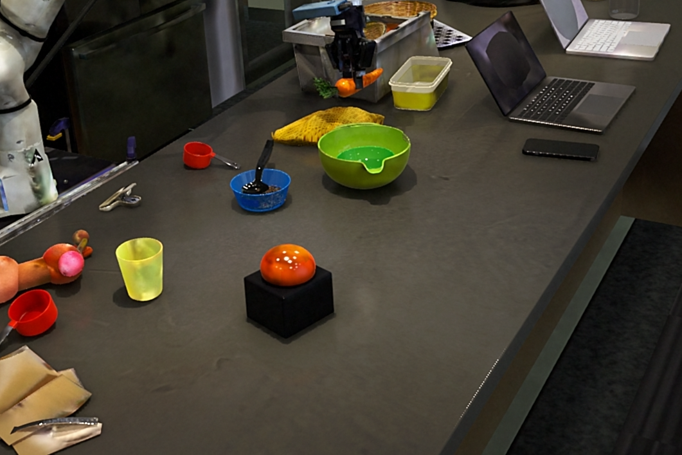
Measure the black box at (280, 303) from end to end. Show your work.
Physical size ≈ 12.9 cm
Edge pixels: (261, 325), (315, 265)
Size in the image = sqrt((315 - 261)^2 + (325 - 265)^2) = 81 px
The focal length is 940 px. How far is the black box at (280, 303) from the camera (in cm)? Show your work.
Depth = focal length * physical size / size in the image = 940 * 12.9 / 81 = 149.7 cm
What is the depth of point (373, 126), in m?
1.978
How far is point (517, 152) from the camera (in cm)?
200.9
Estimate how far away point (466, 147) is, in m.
2.053
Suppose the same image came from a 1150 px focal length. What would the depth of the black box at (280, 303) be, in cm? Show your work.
Depth = focal length * physical size / size in the image = 1150 * 12.9 / 81 = 183.1 cm
